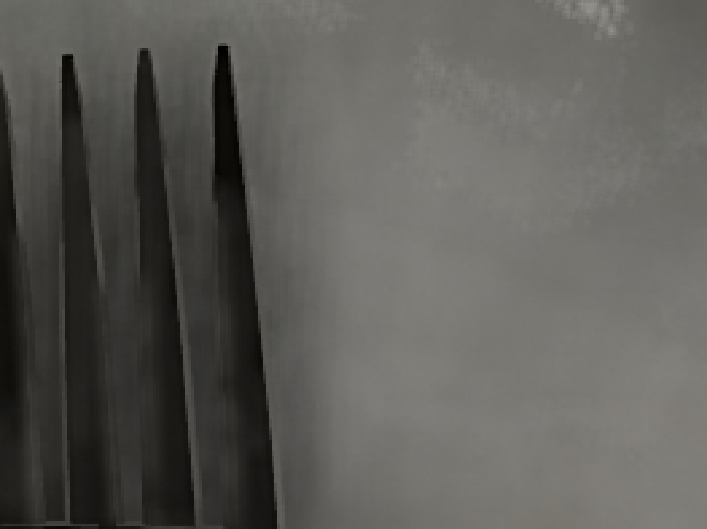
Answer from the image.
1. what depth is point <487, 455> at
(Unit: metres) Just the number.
0.081
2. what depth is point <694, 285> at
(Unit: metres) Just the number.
0.084
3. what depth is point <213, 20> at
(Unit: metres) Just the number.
0.081
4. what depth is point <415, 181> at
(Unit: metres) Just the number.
0.082
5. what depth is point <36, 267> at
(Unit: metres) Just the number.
0.078
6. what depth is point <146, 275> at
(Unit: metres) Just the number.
0.072
